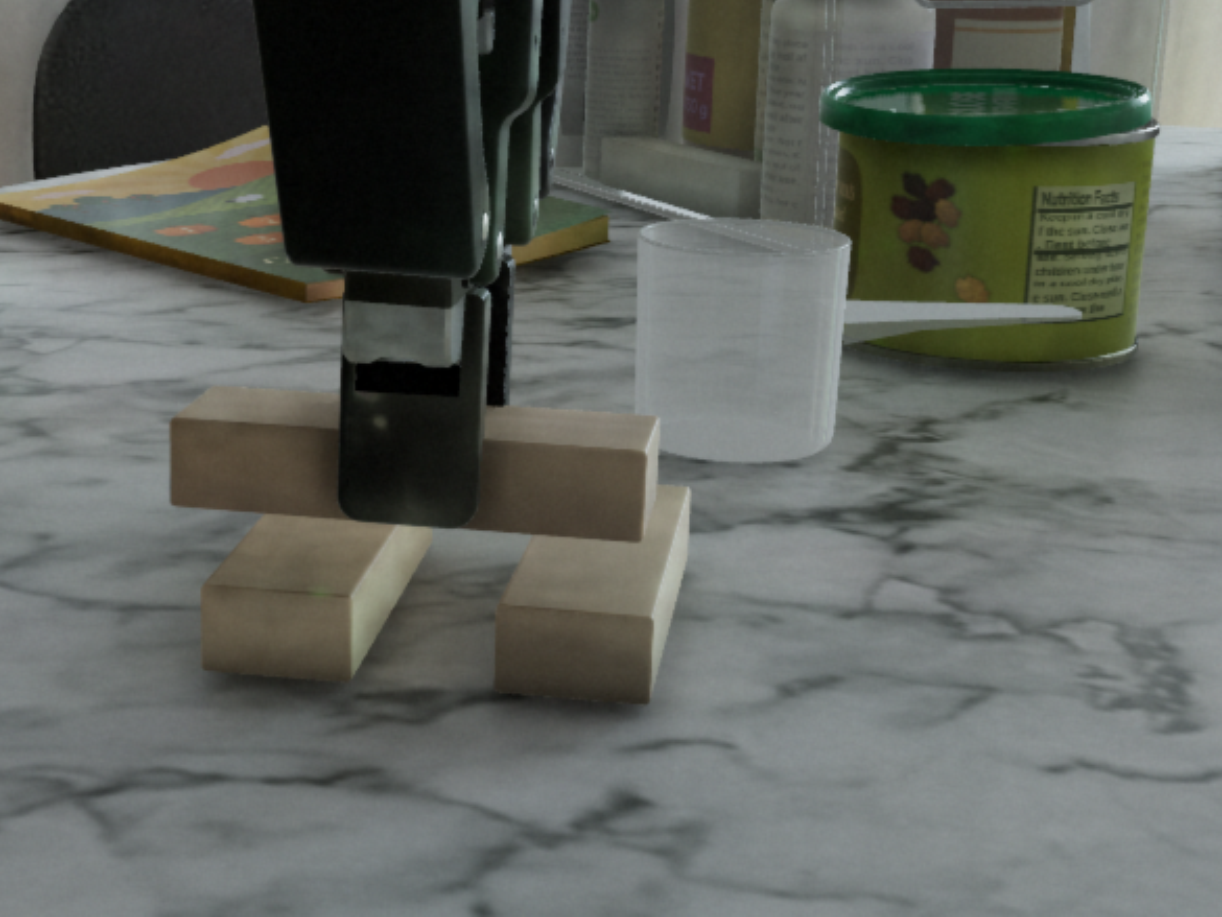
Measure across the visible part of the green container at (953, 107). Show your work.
Real span ≈ 8.4 cm
Opposite edges: (819, 107), (1150, 107)
Span in the image = 1150 − 819 = 331 px
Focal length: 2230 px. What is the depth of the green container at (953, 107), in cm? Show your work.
Distance from the camera = focal length × real span ÷ span in the image = 2230 × 8.4 ÷ 331 = 56.6 cm
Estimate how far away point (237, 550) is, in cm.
37.3
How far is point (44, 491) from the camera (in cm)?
45.9
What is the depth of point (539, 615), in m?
0.348
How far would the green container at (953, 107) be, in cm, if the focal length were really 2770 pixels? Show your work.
Distance from the camera = focal length × real span ÷ span in the image = 2770 × 8.4 ÷ 331 = 70.3 cm
